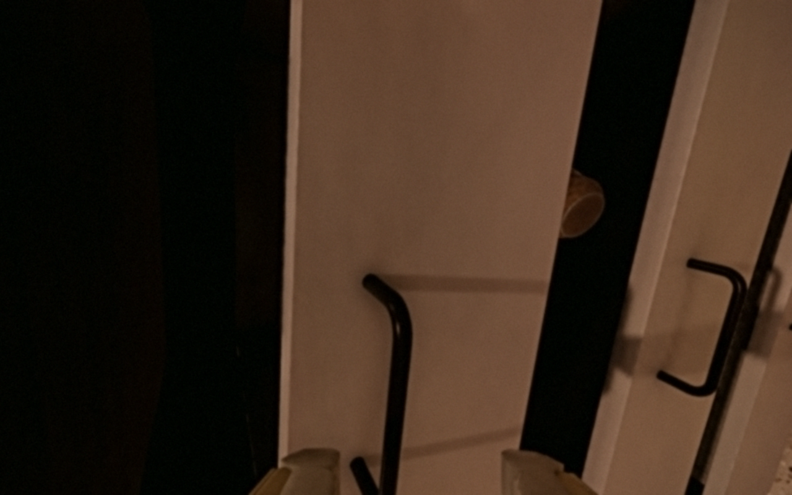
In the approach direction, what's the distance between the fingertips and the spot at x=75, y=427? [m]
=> 0.103 m.
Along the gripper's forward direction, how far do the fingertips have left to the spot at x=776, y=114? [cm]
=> 15.9 cm.
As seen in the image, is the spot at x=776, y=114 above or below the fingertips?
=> Above.
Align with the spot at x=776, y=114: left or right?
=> Right.
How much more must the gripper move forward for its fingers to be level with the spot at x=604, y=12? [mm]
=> 232 mm.
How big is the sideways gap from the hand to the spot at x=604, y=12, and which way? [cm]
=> Right: 18.2 cm.
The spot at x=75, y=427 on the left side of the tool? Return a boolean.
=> True
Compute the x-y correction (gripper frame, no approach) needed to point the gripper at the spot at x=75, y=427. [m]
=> Left: 0.193 m, down: 0.043 m.
